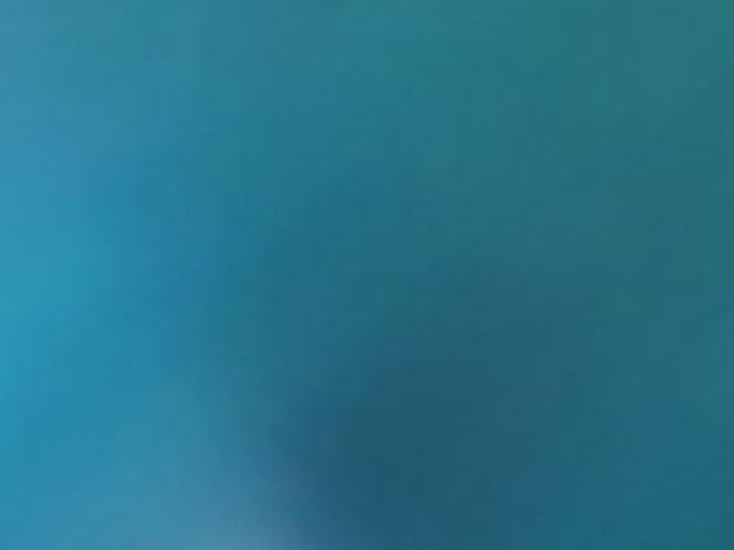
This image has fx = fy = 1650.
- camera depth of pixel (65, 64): 22.4 centimetres
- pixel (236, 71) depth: 22.5 centimetres
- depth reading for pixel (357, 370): 20.9 centimetres
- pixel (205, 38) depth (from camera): 22.6 centimetres
